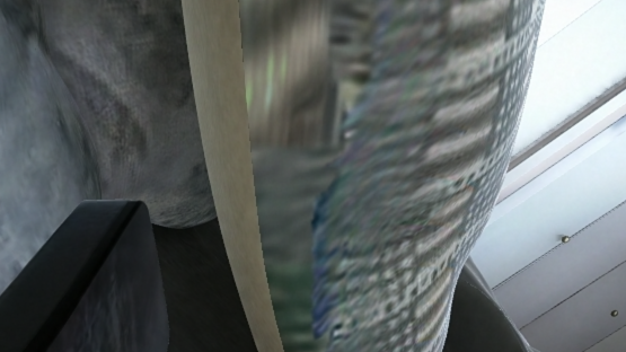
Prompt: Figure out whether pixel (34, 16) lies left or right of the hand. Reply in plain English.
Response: Left, judging by the image.

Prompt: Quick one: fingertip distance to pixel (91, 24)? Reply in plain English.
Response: approx 15 centimetres

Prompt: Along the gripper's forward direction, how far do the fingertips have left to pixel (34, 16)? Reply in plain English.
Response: 9 centimetres.

